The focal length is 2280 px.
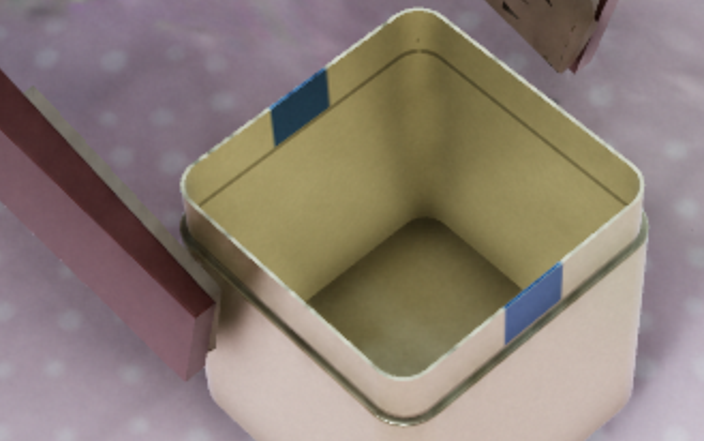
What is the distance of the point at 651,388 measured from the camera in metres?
0.332

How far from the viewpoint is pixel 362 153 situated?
325mm

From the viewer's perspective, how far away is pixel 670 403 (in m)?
0.330

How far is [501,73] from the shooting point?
12.00 inches

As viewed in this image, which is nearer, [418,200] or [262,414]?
[262,414]

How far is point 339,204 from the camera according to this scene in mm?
330

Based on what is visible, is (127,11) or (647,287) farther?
(127,11)

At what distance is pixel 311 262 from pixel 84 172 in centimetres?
4.7

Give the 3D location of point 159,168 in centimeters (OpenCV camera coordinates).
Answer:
(-3.0, -0.8, 35.9)

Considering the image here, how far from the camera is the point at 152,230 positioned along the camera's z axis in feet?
0.977

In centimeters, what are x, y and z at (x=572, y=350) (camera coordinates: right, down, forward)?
(2.9, 1.7, 30.1)

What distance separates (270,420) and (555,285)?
5.1 cm

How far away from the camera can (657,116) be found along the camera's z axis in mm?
358

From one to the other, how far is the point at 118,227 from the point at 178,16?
0.085m

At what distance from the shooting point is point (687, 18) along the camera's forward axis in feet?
1.212

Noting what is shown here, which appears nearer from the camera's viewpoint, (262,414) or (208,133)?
(262,414)
